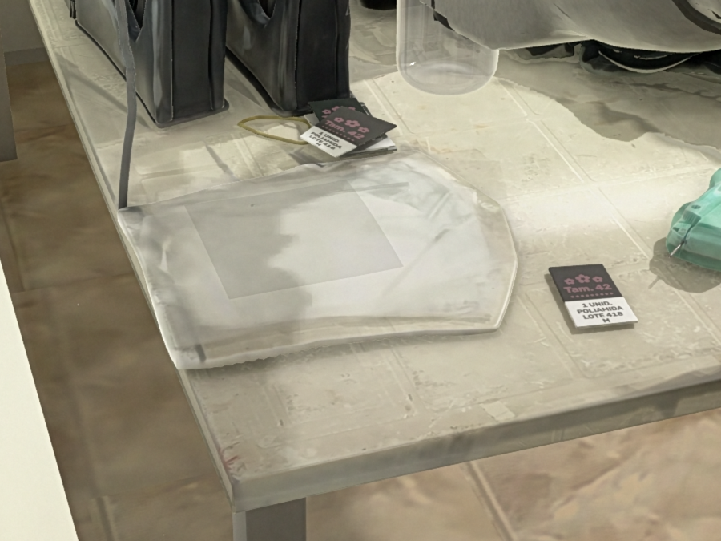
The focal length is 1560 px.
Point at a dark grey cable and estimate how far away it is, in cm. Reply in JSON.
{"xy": [131, 86], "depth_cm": 104.8}
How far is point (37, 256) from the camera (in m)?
2.387
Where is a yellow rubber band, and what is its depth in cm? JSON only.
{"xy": [304, 143], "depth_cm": 119.0}
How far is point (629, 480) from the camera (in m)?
2.017
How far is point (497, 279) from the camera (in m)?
1.041
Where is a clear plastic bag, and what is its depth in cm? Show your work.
Pixel: (238, 251)
Opposite edges: (207, 252), (376, 221)
Apparent size = sqrt((376 - 207)**2 + (252 - 221)**2) = 172 px
Actual size ~ 11.9 cm
Depth = focal length * actual size / apparent size = 1560 * 11.9 / 172 = 107.9 cm
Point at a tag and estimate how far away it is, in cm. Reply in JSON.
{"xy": [341, 134], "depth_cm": 117.0}
